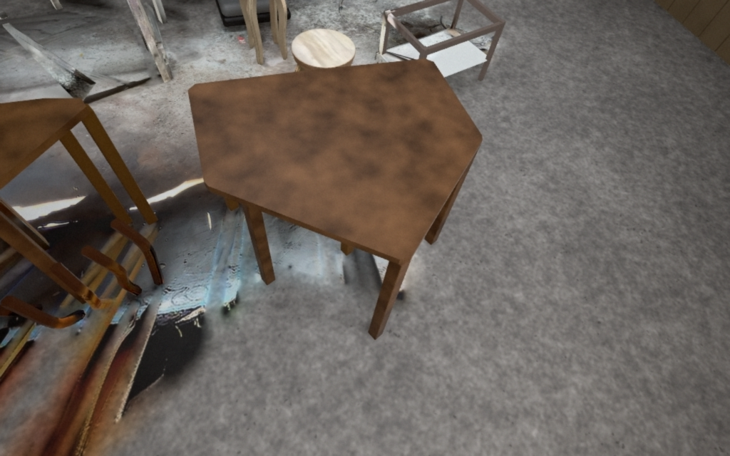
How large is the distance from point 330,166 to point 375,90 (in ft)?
1.435

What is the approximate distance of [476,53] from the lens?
9.345ft

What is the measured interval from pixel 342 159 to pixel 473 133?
0.516m

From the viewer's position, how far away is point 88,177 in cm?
174.3

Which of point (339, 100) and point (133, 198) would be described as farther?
point (133, 198)

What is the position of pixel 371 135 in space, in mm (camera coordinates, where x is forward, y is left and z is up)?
(1512, -22, 336)

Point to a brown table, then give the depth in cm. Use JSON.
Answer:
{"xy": [398, 150], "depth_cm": 148.4}

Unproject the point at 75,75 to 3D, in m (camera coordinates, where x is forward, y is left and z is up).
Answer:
(2.393, 1.664, 0.876)

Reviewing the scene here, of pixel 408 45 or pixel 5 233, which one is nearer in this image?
pixel 5 233

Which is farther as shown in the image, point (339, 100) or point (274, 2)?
point (274, 2)

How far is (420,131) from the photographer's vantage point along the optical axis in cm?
154.8

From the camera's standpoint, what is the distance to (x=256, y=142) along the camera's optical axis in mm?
1444

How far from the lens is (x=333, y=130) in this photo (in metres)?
1.509

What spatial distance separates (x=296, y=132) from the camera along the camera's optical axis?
1.488m

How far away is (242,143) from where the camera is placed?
1435mm

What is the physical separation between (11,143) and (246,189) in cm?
77.8

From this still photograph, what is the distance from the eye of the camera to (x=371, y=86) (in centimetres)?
166.1

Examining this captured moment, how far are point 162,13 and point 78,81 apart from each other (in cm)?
86.7
